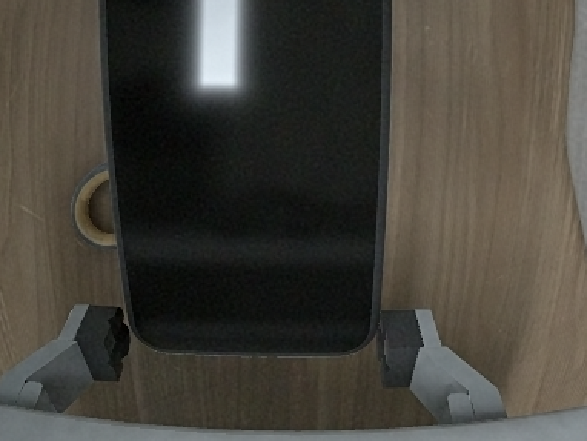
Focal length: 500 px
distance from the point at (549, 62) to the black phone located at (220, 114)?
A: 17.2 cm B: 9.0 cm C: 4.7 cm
A
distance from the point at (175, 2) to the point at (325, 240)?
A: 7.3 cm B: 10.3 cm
A
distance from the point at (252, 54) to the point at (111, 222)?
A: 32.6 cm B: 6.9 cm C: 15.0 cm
C
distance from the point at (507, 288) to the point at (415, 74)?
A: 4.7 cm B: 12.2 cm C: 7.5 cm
B
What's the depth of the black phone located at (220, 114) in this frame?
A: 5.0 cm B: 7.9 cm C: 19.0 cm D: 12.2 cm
D
